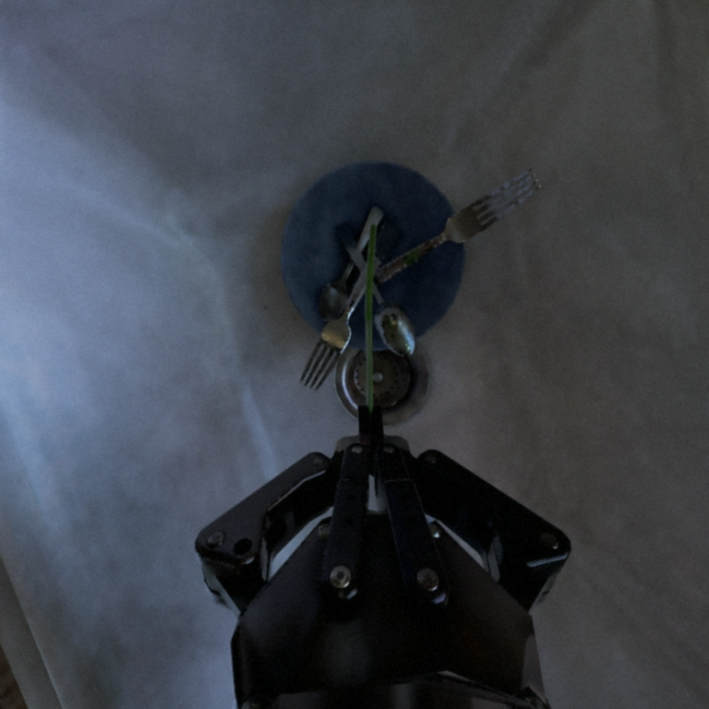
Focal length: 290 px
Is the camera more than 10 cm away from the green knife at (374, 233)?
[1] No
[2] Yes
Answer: [2] Yes
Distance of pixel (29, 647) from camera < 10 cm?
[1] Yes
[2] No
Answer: [2] No
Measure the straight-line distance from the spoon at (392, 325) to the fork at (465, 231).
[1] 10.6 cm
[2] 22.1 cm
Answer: [1] 10.6 cm
